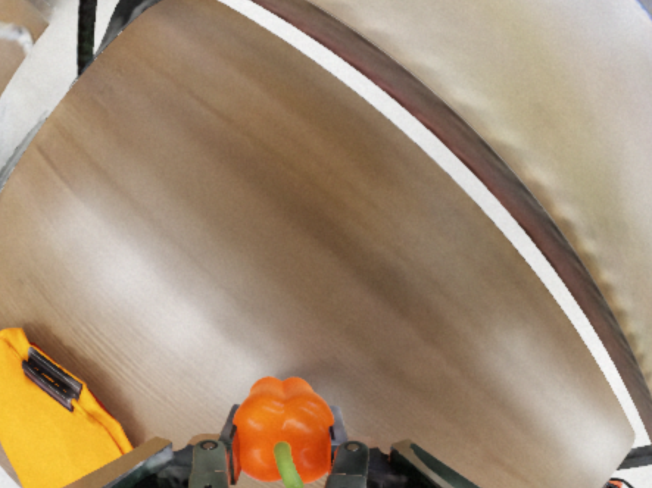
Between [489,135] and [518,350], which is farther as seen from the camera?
[518,350]

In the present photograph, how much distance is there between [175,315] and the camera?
7.36 inches

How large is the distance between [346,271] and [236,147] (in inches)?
3.87

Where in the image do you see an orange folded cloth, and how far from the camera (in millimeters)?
(65, 437), 159 millimeters

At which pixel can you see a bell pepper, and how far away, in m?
(281, 446), 0.120 m

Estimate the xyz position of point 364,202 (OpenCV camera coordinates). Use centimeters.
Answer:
(2.3, -2.5, 19.8)

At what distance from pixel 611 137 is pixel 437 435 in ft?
0.677

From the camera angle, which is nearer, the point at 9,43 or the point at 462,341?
the point at 462,341

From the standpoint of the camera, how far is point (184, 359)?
186 mm

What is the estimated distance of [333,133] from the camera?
198 millimetres

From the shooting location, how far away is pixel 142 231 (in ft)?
0.611

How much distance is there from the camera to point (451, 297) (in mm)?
202

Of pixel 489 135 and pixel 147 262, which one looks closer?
pixel 489 135

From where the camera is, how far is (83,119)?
183 millimetres

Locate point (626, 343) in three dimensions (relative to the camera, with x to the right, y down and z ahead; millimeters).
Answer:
(92, 28, 72)

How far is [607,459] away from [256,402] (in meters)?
0.373

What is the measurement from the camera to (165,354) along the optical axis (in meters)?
0.185

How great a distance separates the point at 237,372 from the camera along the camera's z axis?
7.45 inches
